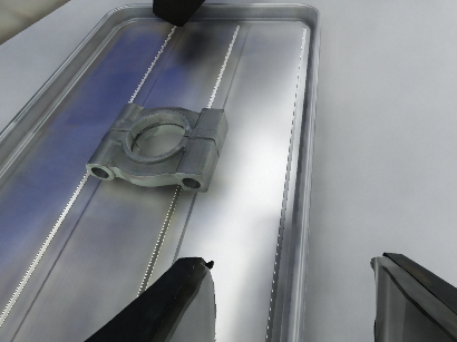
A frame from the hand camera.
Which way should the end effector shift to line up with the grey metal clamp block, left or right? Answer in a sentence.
From the hand's current position, the grey metal clamp block is to the left.

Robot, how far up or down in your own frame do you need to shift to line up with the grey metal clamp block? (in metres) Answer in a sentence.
To line the gripper up with the grey metal clamp block in its own frame, it must move 0.017 m up.

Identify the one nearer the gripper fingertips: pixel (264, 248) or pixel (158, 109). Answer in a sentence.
In the comparison of pixel (264, 248) and pixel (158, 109), the gripper's nearest is pixel (264, 248).

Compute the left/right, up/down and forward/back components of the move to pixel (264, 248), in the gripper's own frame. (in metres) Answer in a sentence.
Move the gripper 0.006 m left, 0.017 m down and 0.048 m forward.

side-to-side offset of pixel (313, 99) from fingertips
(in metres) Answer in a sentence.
To line the gripper up with pixel (313, 99), it needs to move 0.017 m right.

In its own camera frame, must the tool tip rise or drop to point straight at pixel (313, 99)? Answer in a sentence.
To line up on pixel (313, 99), the camera view shows the gripper should go up.

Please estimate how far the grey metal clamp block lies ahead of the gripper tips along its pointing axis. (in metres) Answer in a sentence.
The along-axis distance from the fingertips to the grey metal clamp block works out to 0.080 m.

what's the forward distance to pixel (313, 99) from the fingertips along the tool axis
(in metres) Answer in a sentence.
Pixel (313, 99) lies ahead of the gripper tips, along the gripper axis, by 0.097 m.

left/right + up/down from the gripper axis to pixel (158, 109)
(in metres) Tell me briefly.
Move 0.055 m left and 0.027 m up.

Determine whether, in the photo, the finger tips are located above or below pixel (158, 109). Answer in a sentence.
In the photo, the finger tips are below pixel (158, 109).

